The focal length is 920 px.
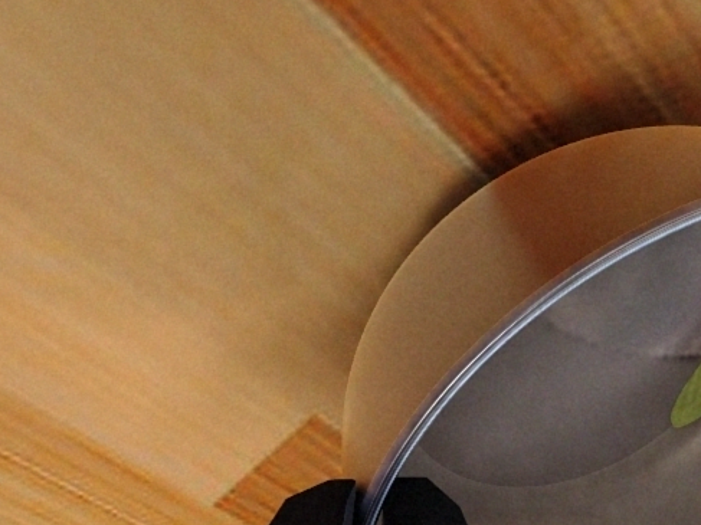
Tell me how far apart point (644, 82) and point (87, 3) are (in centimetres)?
9.7

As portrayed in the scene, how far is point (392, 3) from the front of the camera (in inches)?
5.94

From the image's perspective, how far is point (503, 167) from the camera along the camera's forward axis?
170 mm

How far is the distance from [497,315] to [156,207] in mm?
70

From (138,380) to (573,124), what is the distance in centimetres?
9.5

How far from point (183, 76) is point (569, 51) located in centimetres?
6.7

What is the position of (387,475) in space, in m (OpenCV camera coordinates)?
(0.005, 0.027, 0.117)

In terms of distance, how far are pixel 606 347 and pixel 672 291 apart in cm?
1.7

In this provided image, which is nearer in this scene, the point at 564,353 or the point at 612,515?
the point at 564,353

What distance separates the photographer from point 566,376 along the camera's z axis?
18.7 centimetres

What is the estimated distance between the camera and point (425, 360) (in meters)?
0.124

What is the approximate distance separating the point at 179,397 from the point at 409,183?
0.062 meters

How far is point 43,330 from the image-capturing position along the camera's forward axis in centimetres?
16.8

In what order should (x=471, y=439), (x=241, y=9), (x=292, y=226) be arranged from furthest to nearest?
(x=471, y=439), (x=292, y=226), (x=241, y=9)

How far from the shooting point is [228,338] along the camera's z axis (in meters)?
0.176

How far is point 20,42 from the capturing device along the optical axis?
143mm

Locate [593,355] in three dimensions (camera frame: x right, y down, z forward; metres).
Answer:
(0.050, 0.019, 0.186)

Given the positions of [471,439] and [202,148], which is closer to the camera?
[202,148]

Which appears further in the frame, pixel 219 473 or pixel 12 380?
pixel 219 473

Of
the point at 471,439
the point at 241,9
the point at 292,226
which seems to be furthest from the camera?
the point at 471,439

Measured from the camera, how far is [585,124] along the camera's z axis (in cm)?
16.9

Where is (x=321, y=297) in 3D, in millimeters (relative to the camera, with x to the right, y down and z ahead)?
(-6, 7, 176)

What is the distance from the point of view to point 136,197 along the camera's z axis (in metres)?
0.159
